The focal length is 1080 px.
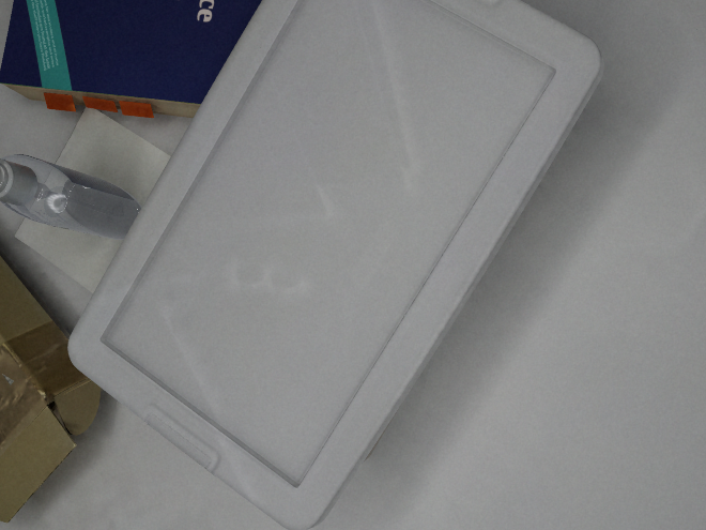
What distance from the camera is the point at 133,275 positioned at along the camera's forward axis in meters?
0.68

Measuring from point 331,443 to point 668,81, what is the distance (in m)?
0.32

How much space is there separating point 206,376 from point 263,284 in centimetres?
6.7

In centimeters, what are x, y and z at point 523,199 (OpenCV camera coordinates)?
(9.5, -3.6, 60.5)

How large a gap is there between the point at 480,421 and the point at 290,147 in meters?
0.23

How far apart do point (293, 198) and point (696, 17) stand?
0.29 m

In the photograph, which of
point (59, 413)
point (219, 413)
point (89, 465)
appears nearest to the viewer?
point (219, 413)

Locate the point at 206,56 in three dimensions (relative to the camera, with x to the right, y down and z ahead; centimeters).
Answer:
(-10.3, -14.7, 76.3)

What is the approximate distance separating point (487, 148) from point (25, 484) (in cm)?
41.5

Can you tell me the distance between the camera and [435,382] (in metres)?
0.74

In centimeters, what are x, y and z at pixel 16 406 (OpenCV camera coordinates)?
(-23.9, 10.0, 76.7)

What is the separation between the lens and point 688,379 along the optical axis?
0.69m

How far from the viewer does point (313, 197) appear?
64.8cm

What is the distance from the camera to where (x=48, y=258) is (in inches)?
32.93

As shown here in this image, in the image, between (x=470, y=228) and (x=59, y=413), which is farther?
(x=59, y=413)

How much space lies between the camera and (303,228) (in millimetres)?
648

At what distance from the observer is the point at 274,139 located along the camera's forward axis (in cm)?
65.9

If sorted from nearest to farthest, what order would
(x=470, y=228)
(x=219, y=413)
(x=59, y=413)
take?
(x=470, y=228) → (x=219, y=413) → (x=59, y=413)

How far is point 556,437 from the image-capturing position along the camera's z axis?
27.95 inches

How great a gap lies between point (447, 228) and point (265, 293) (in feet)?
0.39

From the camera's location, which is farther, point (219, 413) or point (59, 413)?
point (59, 413)

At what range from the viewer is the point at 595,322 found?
70.9 cm

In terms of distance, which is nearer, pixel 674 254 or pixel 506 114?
pixel 506 114
